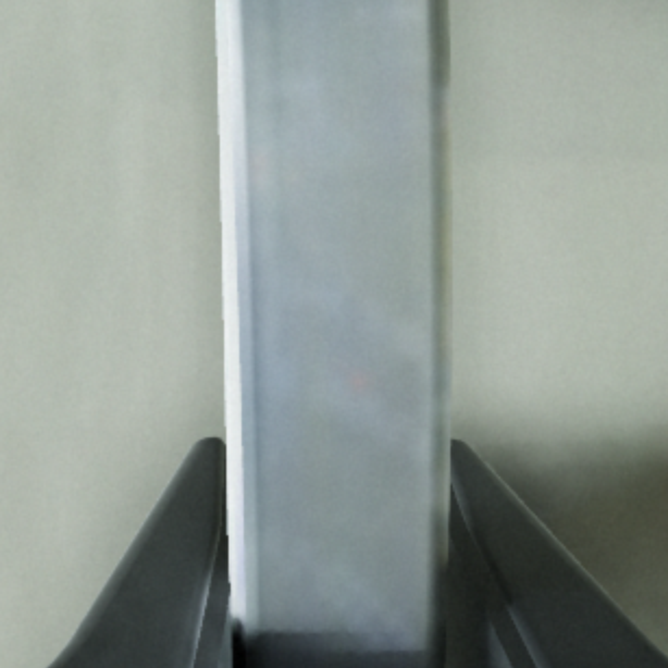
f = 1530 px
how much farther the surface at [83, 538] is than the surface at [342, 357] ... 34 millimetres.
how much farther the surface at [564, 460] is than the surface at [323, 314] ... 36 millimetres.
how much farther the surface at [168, 112] is than the surface at [249, 242] ... 29 millimetres.
the surface at [305, 649] camera depth ... 67 millimetres.
measured distance the surface at [249, 242] to the surface at [168, 112] ... 31 millimetres.
the surface at [323, 314] distance from the surface at [305, 649] ... 15 millimetres.
